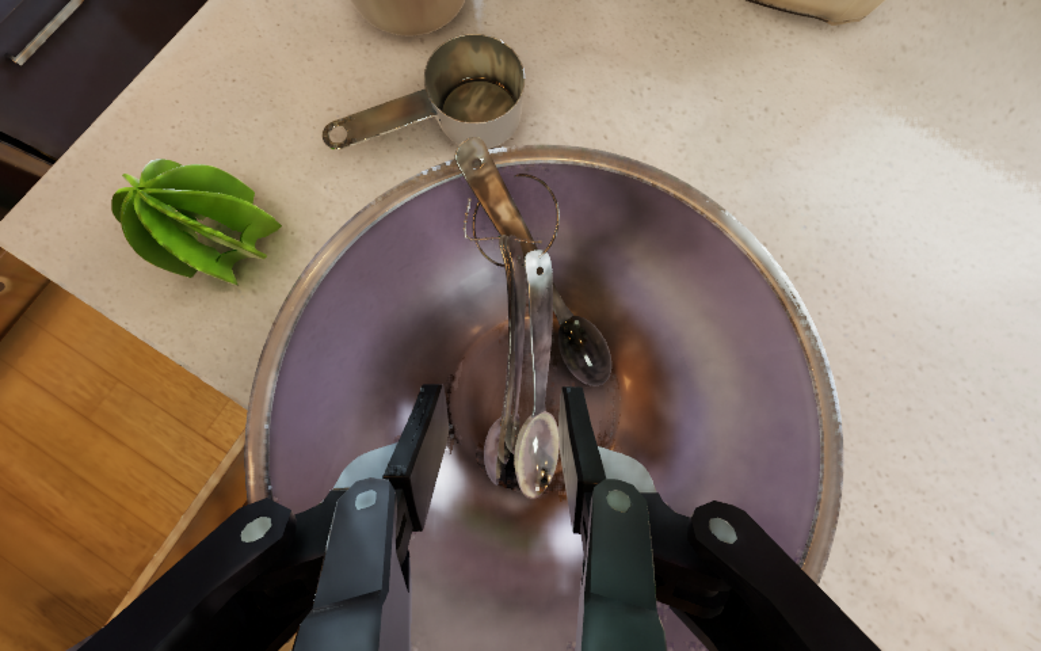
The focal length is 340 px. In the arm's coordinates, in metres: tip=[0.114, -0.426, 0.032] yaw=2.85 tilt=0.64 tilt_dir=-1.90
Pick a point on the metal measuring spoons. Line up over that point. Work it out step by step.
Metal measuring spoons: at (495, 197)
Going straight down, the gripper lands at: (505, 398)
Gap right in the image ~ -0.003 m
Gap up in the image ~ 0.077 m
Image right, in the arm's axes = (cos(yaw), sin(yaw)) = (cos(2.85), sin(2.85)) = (-0.958, 0.287)
Image up, in the arm's axes = (-sin(yaw), cos(yaw)) = (-0.287, -0.958)
Move = gap right * image right + gap up * image up = -0.003 * (-0.958, 0.287) + 0.077 * (-0.287, -0.958) = (-0.019, -0.075) m
Target = tip + move = (0.114, -0.426) + (-0.019, -0.075) = (0.095, -0.501) m
Length of the move = sqrt((-0.019)**2 + (-0.075)**2) = 0.077 m
Lined up to begin with (within 0.02 m)? 0.077 >= 0.02, so no
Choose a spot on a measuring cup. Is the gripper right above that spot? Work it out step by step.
Measuring cup: at (466, 88)
Going straight down, the gripper lands at: (505, 398)
Gap right in the image ~ -0.025 m
Gap up in the image ~ 0.191 m
Image right, in the arm's axes = (cos(yaw), sin(yaw)) = (cos(2.85), sin(2.85)) = (-0.958, 0.287)
Image up, in the arm's axes = (-sin(yaw), cos(yaw)) = (-0.287, -0.958)
Move = gap right * image right + gap up * image up = -0.025 * (-0.958, 0.287) + 0.191 * (-0.287, -0.958) = (-0.031, -0.190) m
Target = tip + move = (0.114, -0.426) + (-0.031, -0.190) = (0.083, -0.616) m
Length of the move = sqrt((-0.031)**2 + (-0.190)**2) = 0.193 m
Lined up (within 0.02 m)? 0.193 >= 0.02, so no
